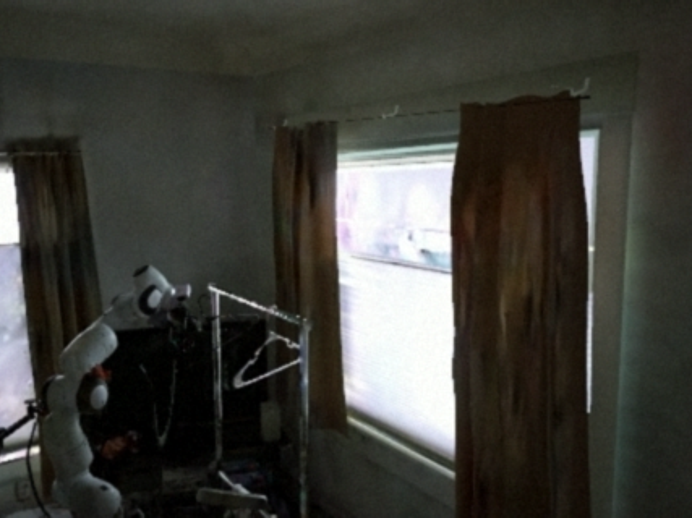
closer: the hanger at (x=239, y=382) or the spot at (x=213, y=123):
the hanger at (x=239, y=382)
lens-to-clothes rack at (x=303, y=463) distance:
2.10 m
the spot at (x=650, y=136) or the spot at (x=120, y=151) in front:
the spot at (x=650, y=136)
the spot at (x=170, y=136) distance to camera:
3.92 m
